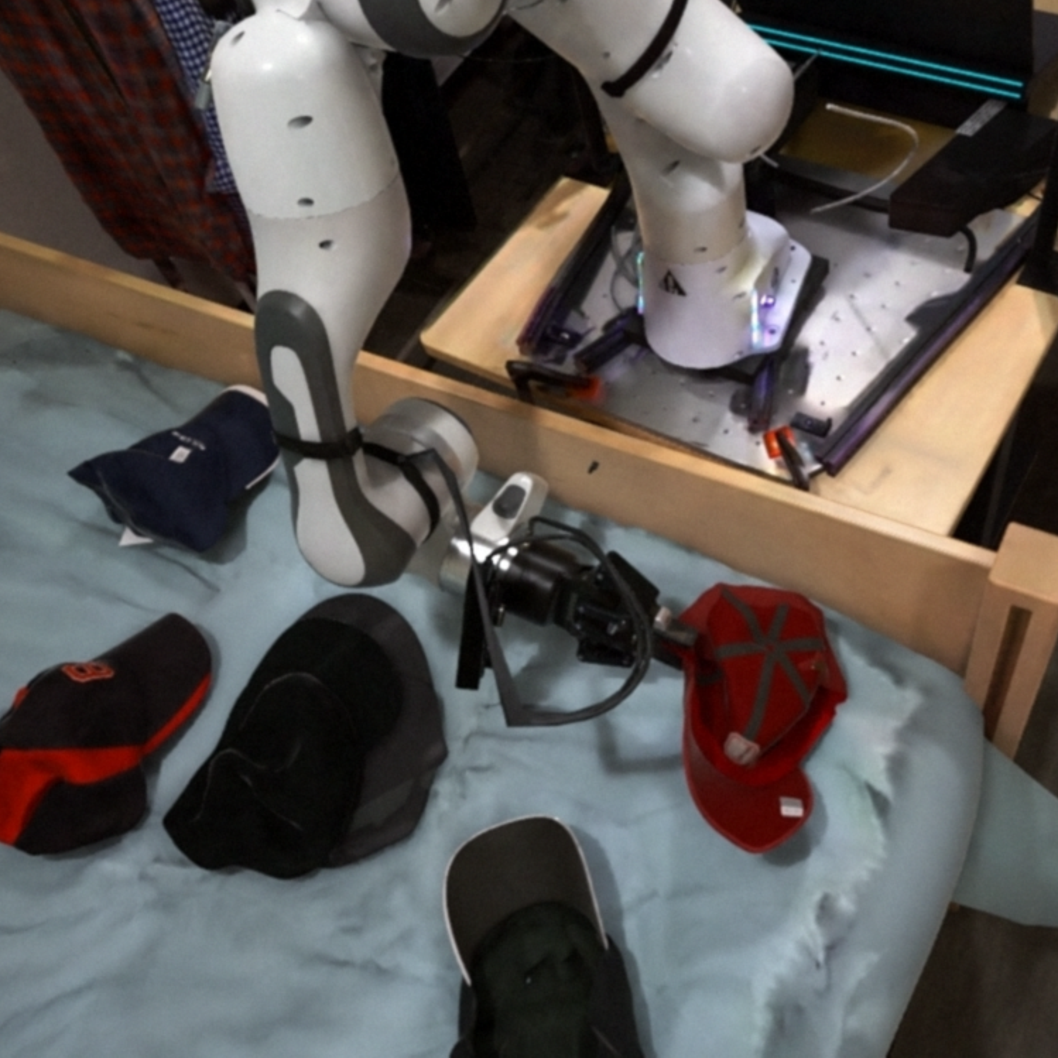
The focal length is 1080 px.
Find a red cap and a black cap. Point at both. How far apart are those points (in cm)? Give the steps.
Red cap: pixel (766, 650), depth: about 95.8 cm
Black cap: pixel (298, 753), depth: about 103.0 cm
Gap in the image plane: about 45.3 cm
Depth gap = 103.0 - 95.8 = 7.2 cm
Distance = sqrt(gap in the image plane^2 + depth gap^2) = sqrt(45.3^2 + 7.2^2) = 45.9 cm
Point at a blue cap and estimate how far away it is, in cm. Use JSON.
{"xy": [235, 434], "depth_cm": 125.7}
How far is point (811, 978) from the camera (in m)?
0.896
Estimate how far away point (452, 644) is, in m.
1.127
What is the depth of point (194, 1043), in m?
0.950
